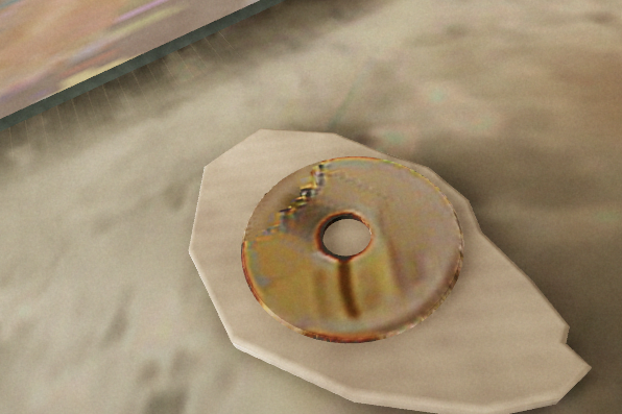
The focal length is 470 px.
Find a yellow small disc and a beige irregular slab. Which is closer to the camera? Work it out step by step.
Yellow small disc: at (302, 267), depth ~ 14.8 cm
Beige irregular slab: at (498, 349), depth ~ 12.2 cm
Compare the depths: 12.2 < 14.8
Answer: beige irregular slab
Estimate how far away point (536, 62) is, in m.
0.20
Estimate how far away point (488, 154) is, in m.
0.17
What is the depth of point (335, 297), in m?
0.14
